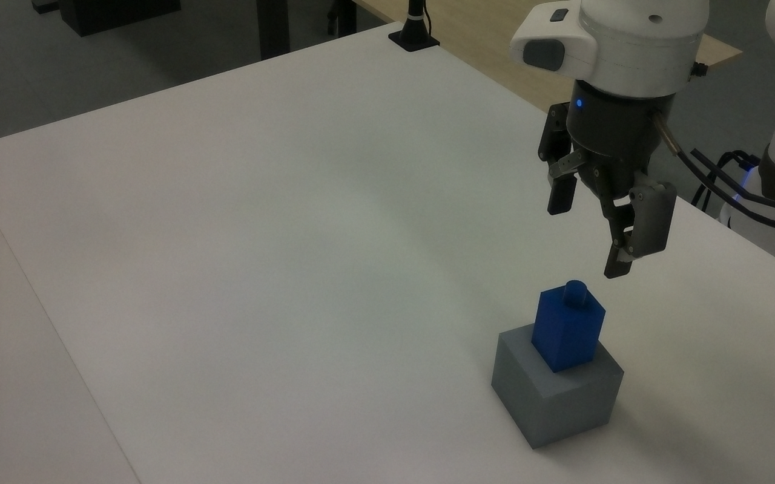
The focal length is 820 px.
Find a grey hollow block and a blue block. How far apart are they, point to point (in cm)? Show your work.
Grey hollow block: at (590, 386), depth ≈ 78.7 cm
Blue block: at (576, 330), depth ≈ 76.3 cm
Gap across the image ≈ 5.9 cm
Depth gap = 78.7 − 76.3 = 2.4 cm
Total distance = √(gap across the image² + depth gap²) = √(5.9² + 2.4²) = 6.4 cm
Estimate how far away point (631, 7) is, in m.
0.545
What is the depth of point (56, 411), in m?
0.847
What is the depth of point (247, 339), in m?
0.929
